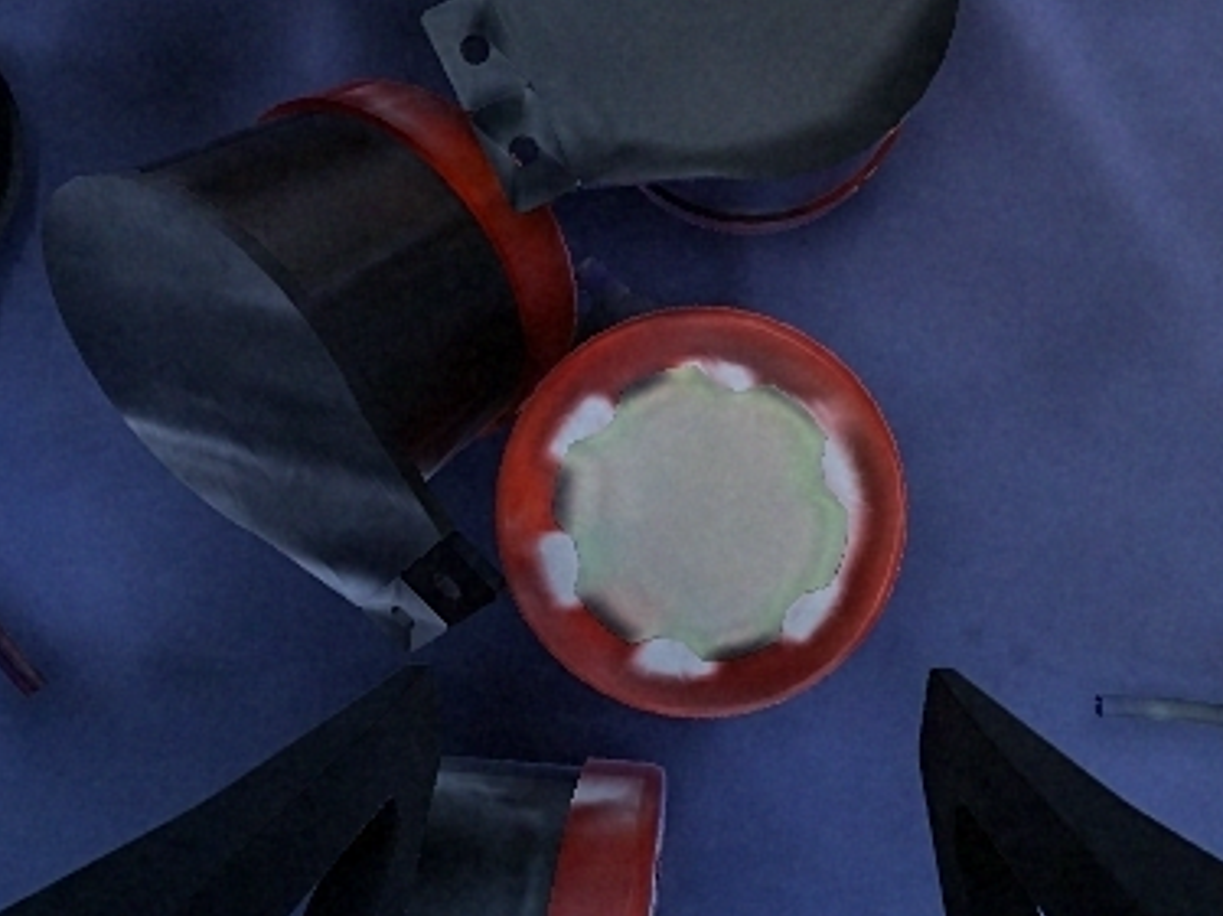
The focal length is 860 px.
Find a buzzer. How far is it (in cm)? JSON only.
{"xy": [764, 539], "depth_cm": 10.6}
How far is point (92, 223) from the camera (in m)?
0.09
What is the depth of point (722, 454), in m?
0.11
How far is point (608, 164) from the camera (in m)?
0.11
